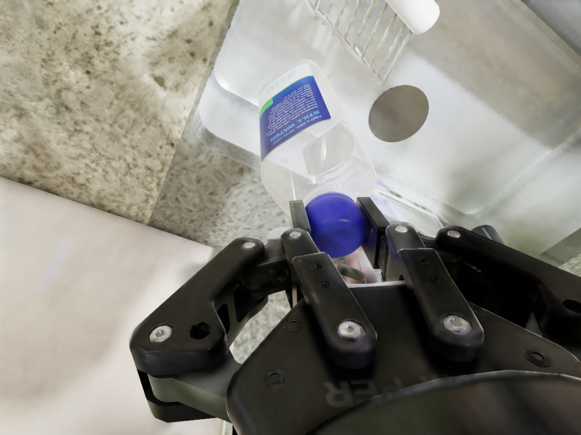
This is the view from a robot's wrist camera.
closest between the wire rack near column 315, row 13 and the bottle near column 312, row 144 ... the bottle
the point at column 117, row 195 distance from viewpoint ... 17.0 inches
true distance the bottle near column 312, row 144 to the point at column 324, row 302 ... 4.1 inches
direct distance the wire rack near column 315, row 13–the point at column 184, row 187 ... 10.1 inches
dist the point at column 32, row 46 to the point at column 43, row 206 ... 7.4 inches
